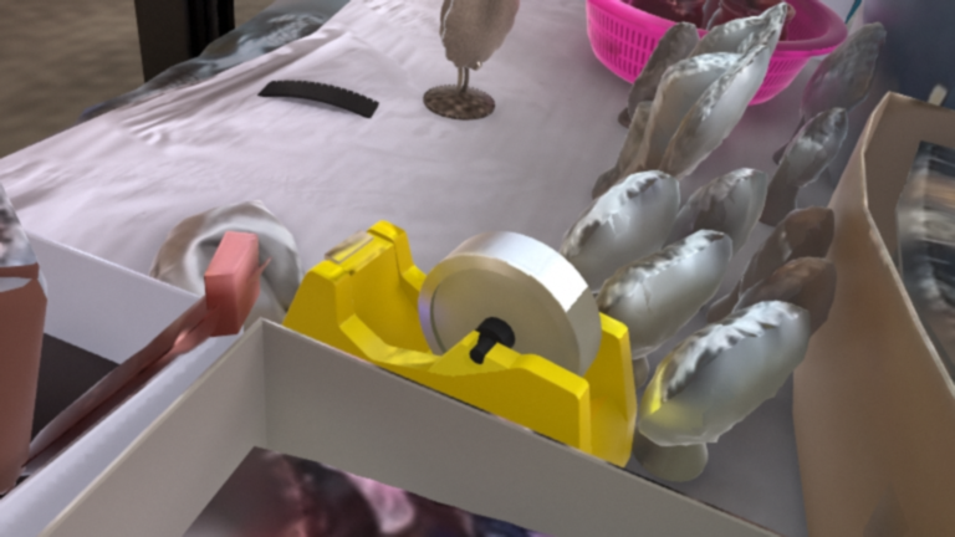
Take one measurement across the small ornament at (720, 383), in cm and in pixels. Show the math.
Real span ≈ 4.4 cm
Edge pixels: (678, 343), (750, 412)
Apparent span = √((750 - 678)² + (412 - 343)²) = 100 px
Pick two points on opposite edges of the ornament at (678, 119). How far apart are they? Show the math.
Real span ≈ 5.7 cm
Edge pixels: (654, 99), (713, 149)
Apparent span = √((713 - 654)² + (149 - 99)²) = 77 px
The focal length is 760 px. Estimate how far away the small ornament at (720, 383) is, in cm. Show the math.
Depth = focal length × real span / apparent span = 760 × 4.4 / 100 = 33.4 cm
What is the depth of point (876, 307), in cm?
35.4
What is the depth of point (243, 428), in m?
0.326
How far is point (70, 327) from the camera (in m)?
0.360
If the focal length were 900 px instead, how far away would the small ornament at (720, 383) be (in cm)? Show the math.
Depth = focal length × real span / apparent span = 900 × 4.4 / 100 = 39.6 cm
